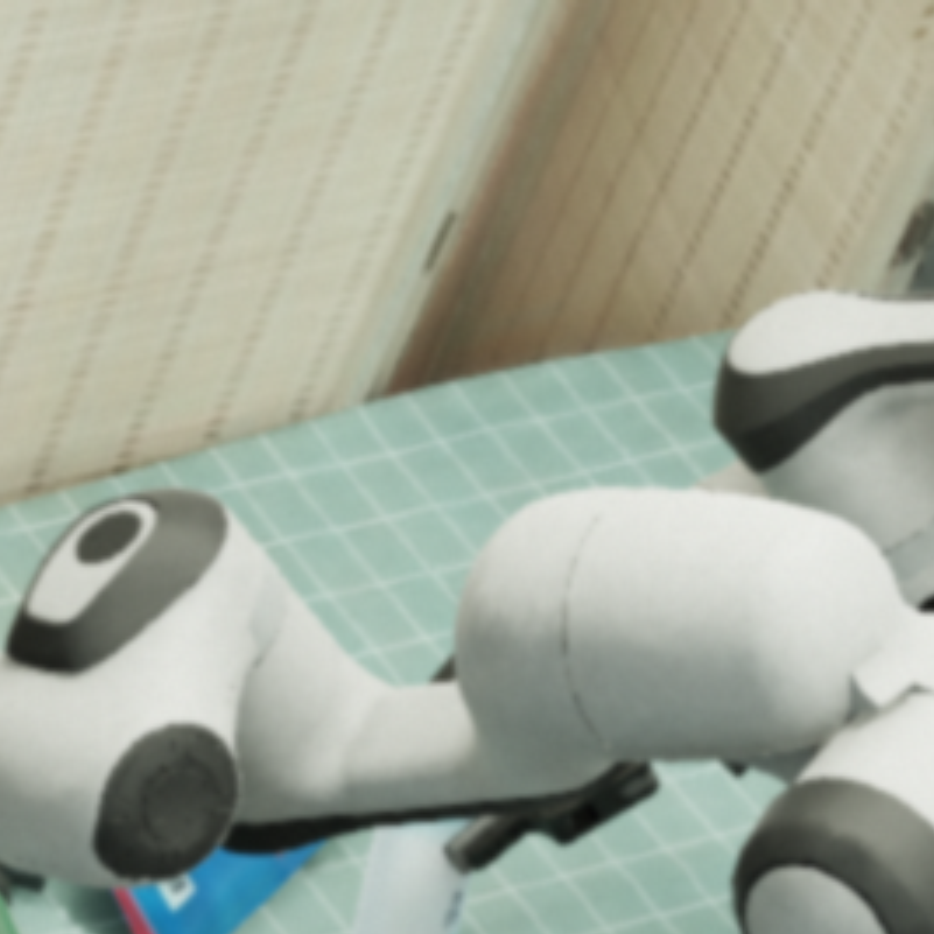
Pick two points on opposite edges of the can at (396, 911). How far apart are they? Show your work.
Real size ≈ 5.1 cm
Endpoints: (357, 902), (457, 925)
Size in the image = √((457 - 357)² + (925 - 902)²) = 103 px
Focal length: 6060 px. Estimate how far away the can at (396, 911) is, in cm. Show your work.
Distance = focal length · real size / size in the image = 6060 · 5.1 / 103 = 300.1 cm
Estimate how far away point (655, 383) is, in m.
3.749
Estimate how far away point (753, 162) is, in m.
3.782
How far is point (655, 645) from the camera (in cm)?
237.5
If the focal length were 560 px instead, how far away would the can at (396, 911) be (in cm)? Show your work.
Distance = focal length · real size / size in the image = 560 · 5.1 / 103 = 27.7 cm
